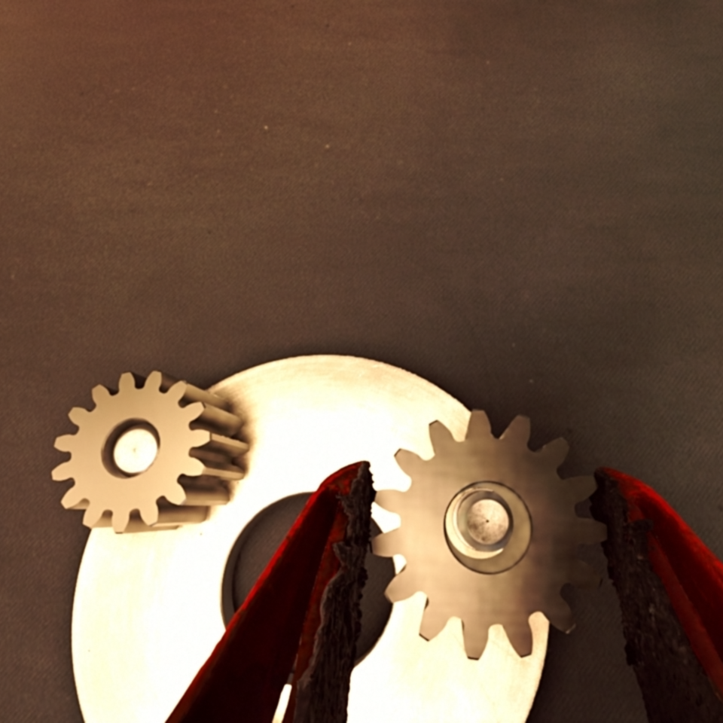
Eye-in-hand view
Find the left/right offset of the metal gear at (188,490) relative to the tips of the gripper. Reply in plain English.
Just about 7.4 cm left.

How far ahead of your fingertips is the metal gear at (188,490), counting only the way the gripper faces? Reply in plain English.
Still 1.8 cm.

